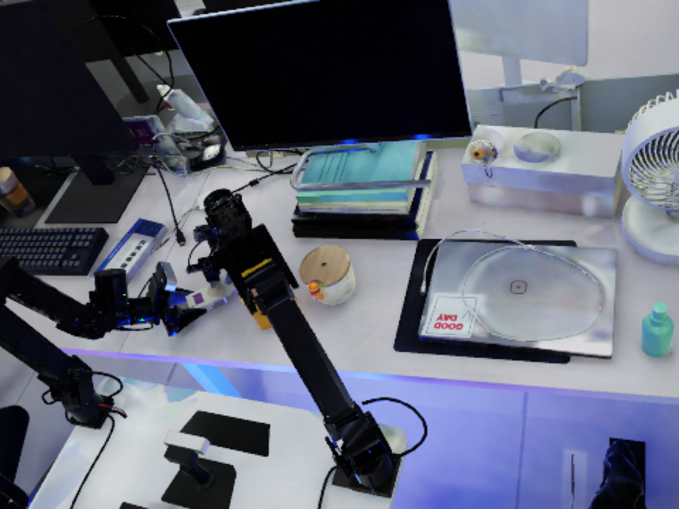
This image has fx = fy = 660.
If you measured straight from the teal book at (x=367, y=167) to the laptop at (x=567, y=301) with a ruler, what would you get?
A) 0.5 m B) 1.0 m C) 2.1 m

A) 0.5 m

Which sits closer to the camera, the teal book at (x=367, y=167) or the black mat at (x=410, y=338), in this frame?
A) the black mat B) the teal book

A) the black mat

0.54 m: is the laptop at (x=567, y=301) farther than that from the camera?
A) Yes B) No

A) Yes

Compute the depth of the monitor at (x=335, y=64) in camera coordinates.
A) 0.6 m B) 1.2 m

B) 1.2 m

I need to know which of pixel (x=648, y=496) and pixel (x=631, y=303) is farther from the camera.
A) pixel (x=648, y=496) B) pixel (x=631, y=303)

A) pixel (x=648, y=496)

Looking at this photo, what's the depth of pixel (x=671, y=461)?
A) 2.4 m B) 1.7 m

B) 1.7 m

